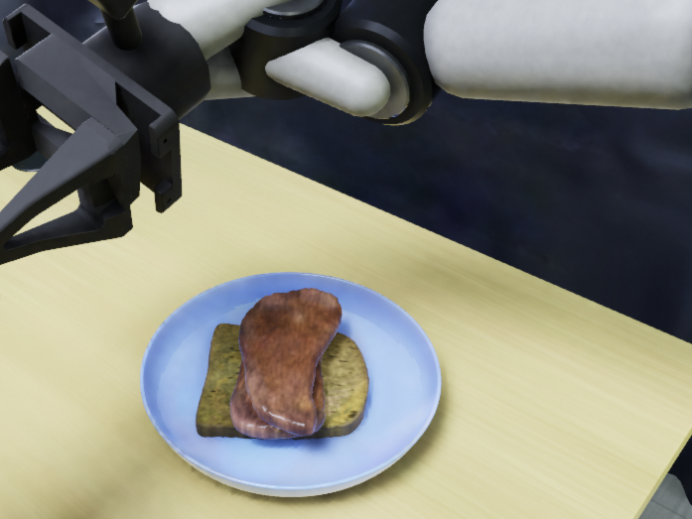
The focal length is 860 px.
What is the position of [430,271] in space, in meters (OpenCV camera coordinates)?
(0.070, 0.011, 0.749)

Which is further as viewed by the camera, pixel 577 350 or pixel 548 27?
pixel 577 350

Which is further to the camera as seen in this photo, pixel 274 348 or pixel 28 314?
pixel 28 314

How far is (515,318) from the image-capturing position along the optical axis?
2.317ft

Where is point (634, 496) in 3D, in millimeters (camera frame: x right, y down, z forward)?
(183, 153, 576)

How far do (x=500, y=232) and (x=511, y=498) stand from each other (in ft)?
2.897

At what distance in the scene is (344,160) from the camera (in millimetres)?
1498

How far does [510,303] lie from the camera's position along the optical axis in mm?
720

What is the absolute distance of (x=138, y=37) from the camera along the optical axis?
0.386 metres

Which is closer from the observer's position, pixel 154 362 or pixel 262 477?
pixel 262 477

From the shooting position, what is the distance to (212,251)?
29.88 inches

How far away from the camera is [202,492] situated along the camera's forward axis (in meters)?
0.556

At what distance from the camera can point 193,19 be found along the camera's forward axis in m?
0.403

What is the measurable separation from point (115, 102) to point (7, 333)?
0.365 meters

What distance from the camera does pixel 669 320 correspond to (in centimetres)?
131.8

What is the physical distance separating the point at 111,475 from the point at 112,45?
11.99 inches

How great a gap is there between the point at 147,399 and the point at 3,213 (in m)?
0.254

